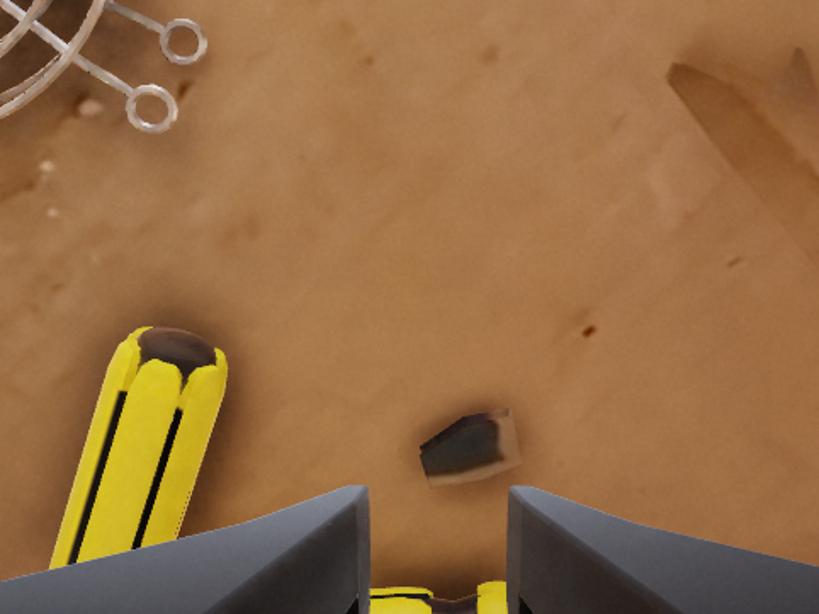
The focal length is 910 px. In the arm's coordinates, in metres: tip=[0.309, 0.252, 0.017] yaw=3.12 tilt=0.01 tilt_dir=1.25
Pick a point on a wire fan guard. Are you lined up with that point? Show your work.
Wire fan guard: at (135, 96)
Spot straight below the gripper: (438, 354)
Gap right in the picture ≈ -0.050 m
Gap up in the picture ≈ 0.048 m
Picture right, in the arm's axes = (cos(yaw), sin(yaw)) = (cos(3.12), sin(3.12)) = (-1.000, 0.022)
Picture up, in the arm's axes = (-sin(yaw), cos(yaw)) = (-0.022, -1.000)
Move = gap right × picture right + gap up × picture up = -0.050 × (-1.000, 0.022) + 0.048 × (-0.022, -1.000) = (0.049, -0.049) m
Target = tip + move = (0.309, 0.252) + (0.049, -0.049) = (0.358, 0.203) m
Distance to move = √(0.049² + (-0.049)²) = 0.069 m
Lined up (within 0.02 m)? 0.069 ≥ 0.02, so no
